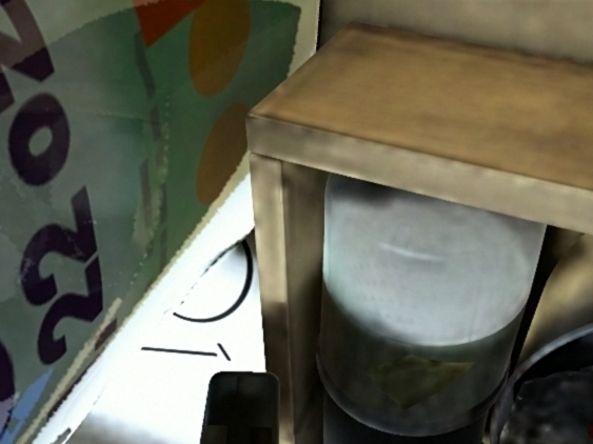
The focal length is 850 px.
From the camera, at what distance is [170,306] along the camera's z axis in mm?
156

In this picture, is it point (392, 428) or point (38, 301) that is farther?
point (392, 428)

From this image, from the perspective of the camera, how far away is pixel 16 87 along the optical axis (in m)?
0.089

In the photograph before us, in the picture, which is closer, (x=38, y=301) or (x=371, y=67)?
(x=38, y=301)

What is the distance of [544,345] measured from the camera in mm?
139

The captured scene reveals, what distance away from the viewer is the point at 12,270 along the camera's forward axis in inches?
3.78

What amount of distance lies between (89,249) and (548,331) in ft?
0.253

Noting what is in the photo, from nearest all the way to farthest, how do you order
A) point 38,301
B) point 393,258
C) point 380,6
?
1. point 38,301
2. point 393,258
3. point 380,6

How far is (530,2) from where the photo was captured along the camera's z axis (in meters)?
0.139

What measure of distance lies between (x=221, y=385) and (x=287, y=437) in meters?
0.049

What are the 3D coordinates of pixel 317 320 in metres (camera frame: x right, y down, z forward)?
(0.004, 0.019, 0.166)

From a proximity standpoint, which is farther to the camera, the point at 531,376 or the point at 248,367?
the point at 248,367

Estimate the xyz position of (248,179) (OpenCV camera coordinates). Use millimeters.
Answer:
(-9, -8, 157)

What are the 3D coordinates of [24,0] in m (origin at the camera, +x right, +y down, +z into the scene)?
(-0.028, -0.023, 0.089)

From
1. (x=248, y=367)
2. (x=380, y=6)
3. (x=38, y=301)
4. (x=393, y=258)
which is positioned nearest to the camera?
(x=38, y=301)

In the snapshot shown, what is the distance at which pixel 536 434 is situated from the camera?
150 millimetres

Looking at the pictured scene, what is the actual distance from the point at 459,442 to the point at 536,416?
0.019m

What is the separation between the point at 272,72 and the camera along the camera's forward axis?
146 millimetres

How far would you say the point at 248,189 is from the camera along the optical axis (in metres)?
0.161

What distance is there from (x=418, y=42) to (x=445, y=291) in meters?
0.044

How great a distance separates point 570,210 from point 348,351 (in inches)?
2.15

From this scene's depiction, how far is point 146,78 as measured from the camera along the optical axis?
110mm
